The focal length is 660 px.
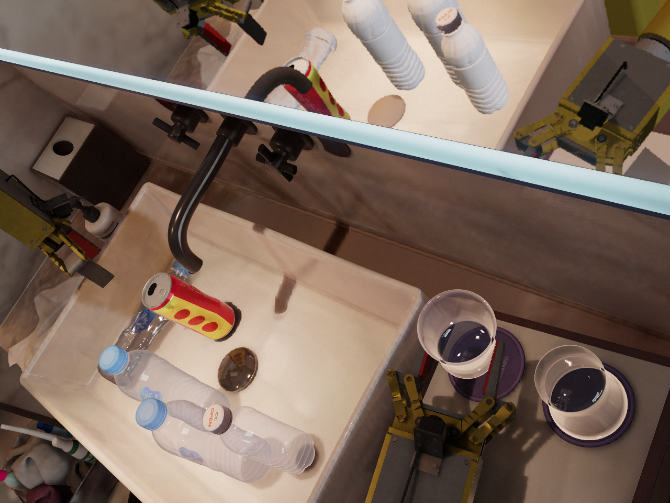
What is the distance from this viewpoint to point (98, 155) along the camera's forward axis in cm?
133.2

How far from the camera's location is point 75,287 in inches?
52.96

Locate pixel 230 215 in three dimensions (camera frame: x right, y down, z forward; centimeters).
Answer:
(-15.3, -5.3, 97.1)

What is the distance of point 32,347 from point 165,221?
422 millimetres

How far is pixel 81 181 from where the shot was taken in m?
1.32

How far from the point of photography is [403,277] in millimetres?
964

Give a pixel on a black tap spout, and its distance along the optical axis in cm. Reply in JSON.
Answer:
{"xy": [237, 128], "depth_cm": 83.2}

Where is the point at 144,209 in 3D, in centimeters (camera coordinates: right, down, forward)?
(-32.3, -7.0, 111.9)

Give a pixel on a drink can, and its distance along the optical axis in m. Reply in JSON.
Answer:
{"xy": [204, 319], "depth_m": 0.976}

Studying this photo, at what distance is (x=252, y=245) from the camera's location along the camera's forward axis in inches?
39.19

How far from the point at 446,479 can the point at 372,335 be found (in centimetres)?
29.4

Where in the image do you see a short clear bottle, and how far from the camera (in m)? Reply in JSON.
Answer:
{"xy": [266, 435], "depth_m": 0.767}

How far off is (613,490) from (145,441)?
2.177 ft

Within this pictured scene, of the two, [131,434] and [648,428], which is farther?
[131,434]

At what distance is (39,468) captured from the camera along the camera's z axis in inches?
78.55

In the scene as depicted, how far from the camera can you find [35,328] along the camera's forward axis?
4.460 feet

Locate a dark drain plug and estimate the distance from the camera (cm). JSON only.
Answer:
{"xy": [236, 367], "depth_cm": 97.4}

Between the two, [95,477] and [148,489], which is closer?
[148,489]

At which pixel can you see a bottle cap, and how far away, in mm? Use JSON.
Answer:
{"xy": [214, 416], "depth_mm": 733}

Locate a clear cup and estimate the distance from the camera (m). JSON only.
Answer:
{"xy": [471, 328], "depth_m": 0.699}

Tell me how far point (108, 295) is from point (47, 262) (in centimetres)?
42.7

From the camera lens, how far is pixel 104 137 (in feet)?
4.36

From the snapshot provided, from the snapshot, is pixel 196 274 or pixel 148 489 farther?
pixel 196 274
